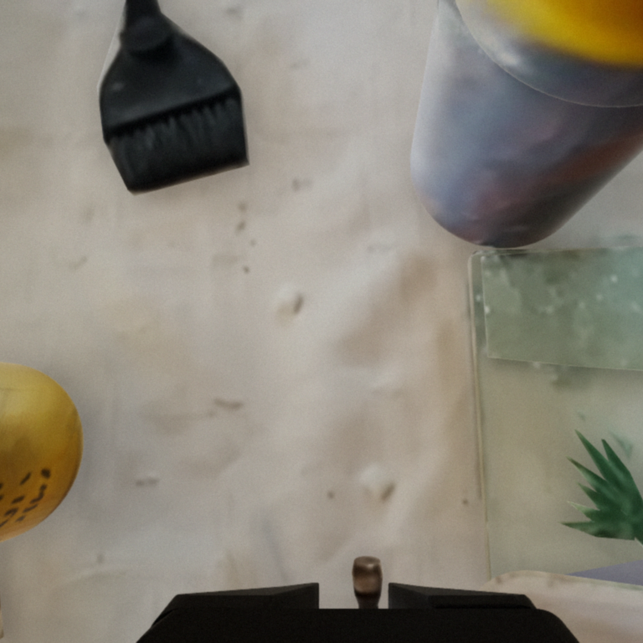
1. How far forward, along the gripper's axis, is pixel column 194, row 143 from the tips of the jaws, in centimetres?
2 centimetres
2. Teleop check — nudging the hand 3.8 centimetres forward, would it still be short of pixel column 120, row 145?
no
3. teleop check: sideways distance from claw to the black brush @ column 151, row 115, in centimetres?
left by 8 centimetres
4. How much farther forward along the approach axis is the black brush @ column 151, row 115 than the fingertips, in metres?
0.02 metres
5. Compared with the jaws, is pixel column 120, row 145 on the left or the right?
left
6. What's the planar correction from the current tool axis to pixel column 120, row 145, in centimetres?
left by 9 centimetres, up by 16 centimetres
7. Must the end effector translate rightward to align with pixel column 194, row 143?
no
